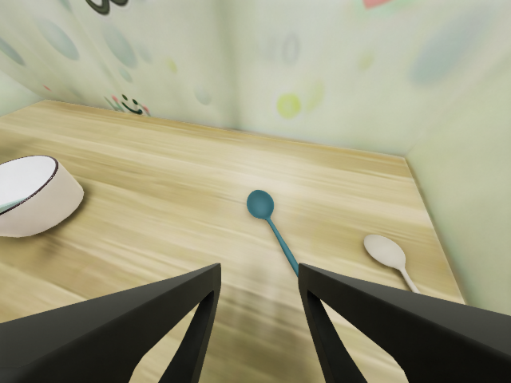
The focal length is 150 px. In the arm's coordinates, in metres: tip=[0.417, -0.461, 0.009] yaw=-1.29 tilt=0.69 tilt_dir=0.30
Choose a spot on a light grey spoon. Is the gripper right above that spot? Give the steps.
Light grey spoon: at (380, 243)
Going straight down, the gripper lands at: (258, 288)
Gap right in the image ≈ 0.152 m
Gap up in the image ≈ 0.047 m
Image right, in the arm's axes = (cos(yaw), sin(yaw)) = (cos(-1.29), sin(-1.29)) = (0.277, -0.961)
Image up, in the arm's axes = (-sin(yaw), cos(yaw)) = (0.961, 0.277)
Move = gap right × image right + gap up × image up = 0.152 × (0.277, -0.961) + 0.047 × (0.961, 0.277) = (0.087, -0.133) m
New position = tip + move = (0.417, -0.461) + (0.087, -0.133) = (0.504, -0.594) m
Length of the move = √(0.087² + (-0.133)²) = 0.159 m
Lined up (within 0.02 m)? 0.159 ≥ 0.02, so no
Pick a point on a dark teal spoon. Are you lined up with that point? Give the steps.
Dark teal spoon: at (261, 203)
Going straight down, the gripper lands at: (258, 288)
Gap right in the image ≈ 0.005 m
Gap up in the image ≈ 0.110 m
Image right, in the arm's axes = (cos(yaw), sin(yaw)) = (cos(-1.29), sin(-1.29)) = (0.277, -0.961)
Image up, in the arm's axes = (-sin(yaw), cos(yaw)) = (0.961, 0.277)
Move = gap right × image right + gap up × image up = 0.005 × (0.277, -0.961) + 0.110 × (0.961, 0.277) = (0.107, 0.026) m
New position = tip + move = (0.417, -0.461) + (0.107, 0.026) = (0.524, -0.435) m
Length of the move = √(0.107² + 0.026²) = 0.110 m
Lined up (within 0.02 m)? 0.110 ≥ 0.02, so no
